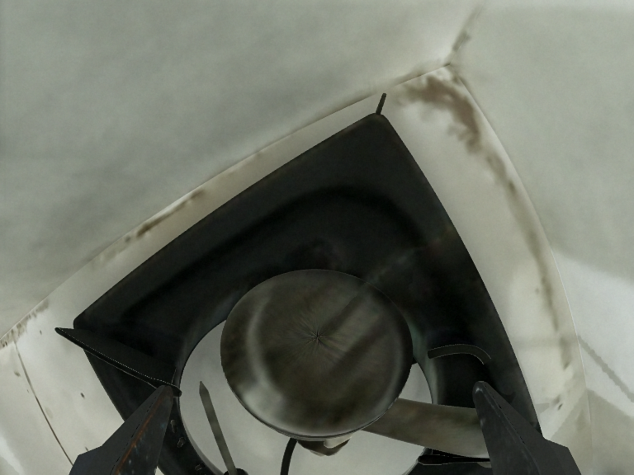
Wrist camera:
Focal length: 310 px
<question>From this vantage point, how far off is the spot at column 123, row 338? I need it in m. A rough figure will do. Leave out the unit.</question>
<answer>0.15</answer>
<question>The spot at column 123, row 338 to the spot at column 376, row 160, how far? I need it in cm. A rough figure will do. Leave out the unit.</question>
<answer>17</answer>
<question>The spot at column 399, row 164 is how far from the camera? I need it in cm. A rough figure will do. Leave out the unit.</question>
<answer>13</answer>
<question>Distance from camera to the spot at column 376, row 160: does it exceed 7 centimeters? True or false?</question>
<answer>true</answer>
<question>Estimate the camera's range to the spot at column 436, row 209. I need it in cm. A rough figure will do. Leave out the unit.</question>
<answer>13</answer>
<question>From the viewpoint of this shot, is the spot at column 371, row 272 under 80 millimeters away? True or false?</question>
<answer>false</answer>
